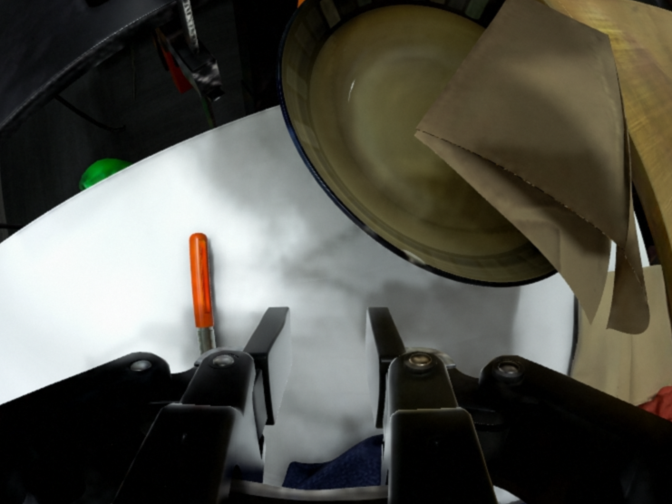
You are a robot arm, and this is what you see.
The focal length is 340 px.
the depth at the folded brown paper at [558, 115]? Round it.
About 13cm.

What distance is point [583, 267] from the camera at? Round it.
Roughly 14cm from the viewpoint.

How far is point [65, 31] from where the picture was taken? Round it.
Point [65, 31] sits about 14cm away.

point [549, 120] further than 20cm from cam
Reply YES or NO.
NO.

